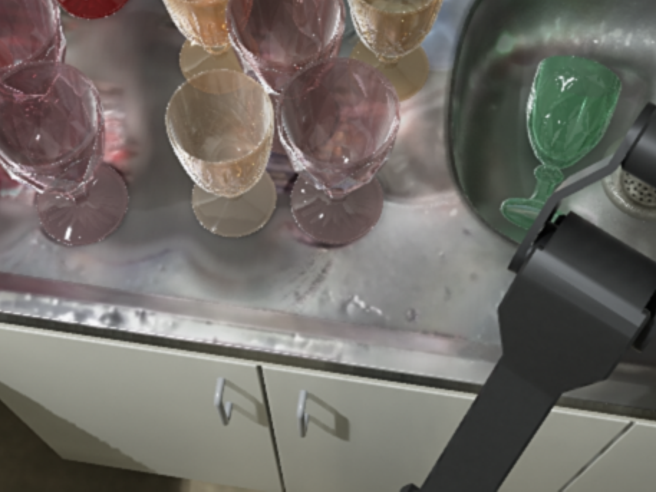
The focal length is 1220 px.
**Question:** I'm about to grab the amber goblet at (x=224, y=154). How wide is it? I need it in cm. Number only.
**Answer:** 6.9

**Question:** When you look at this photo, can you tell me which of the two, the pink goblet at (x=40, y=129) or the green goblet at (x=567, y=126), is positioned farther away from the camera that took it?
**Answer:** green goblet

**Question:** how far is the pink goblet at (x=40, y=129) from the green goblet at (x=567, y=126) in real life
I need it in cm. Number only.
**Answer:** 47.6

